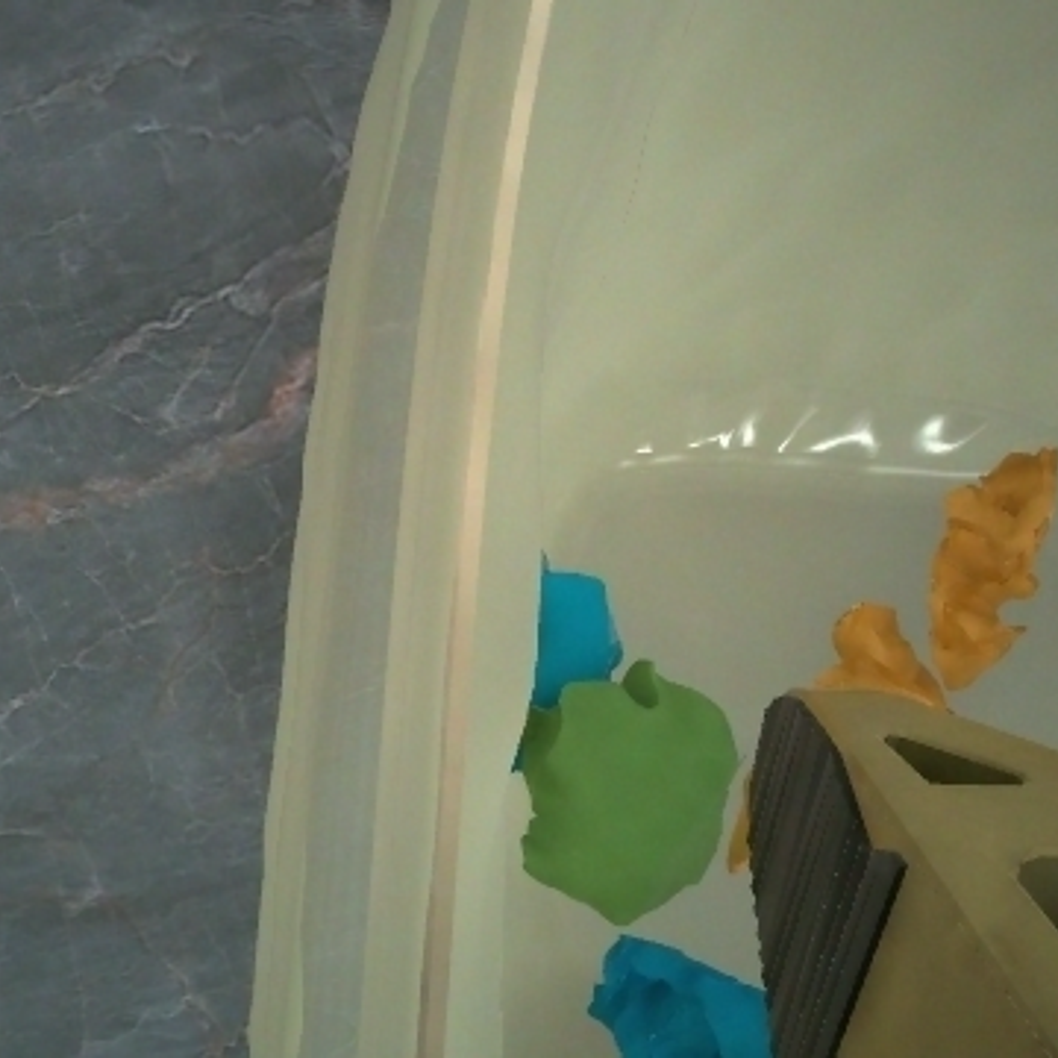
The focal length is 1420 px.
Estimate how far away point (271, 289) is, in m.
0.382
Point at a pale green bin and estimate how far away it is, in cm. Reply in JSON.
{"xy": [456, 668], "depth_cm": 7.5}
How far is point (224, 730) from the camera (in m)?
0.371
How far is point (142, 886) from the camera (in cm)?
36.7
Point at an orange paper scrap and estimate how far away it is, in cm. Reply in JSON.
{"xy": [1015, 518], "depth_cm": 34.8}
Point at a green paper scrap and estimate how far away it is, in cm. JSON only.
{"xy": [615, 833], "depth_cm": 30.1}
